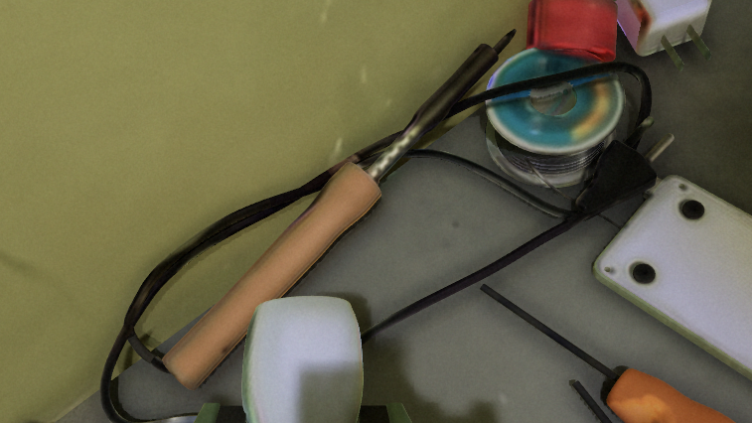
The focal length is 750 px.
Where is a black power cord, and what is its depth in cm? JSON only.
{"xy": [619, 173], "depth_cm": 30.3}
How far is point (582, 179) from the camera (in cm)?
32.3
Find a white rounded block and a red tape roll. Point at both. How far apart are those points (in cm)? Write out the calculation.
White rounded block: at (283, 386), depth ≈ 19.7 cm
Red tape roll: at (583, 20), depth ≈ 32.1 cm
Offset across the image ≈ 17.4 cm
Depth offset = 32.1 − 19.7 = 12.4 cm
Distance = √(offset across the image² + depth offset²) = √(17.4² + 12.4²) = 21.4 cm
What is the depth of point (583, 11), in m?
0.321
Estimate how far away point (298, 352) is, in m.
0.201
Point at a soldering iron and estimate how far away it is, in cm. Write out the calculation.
Pixel: (251, 287)
Edges: (174, 376), (491, 46)
Span in the image = √((491 − 174)² + (376 − 46)²) = 458 px
Physical span ≈ 19.5 cm
Depth = focal length × physical span / span in the image = 750 × 19.5 / 458 = 31.9 cm
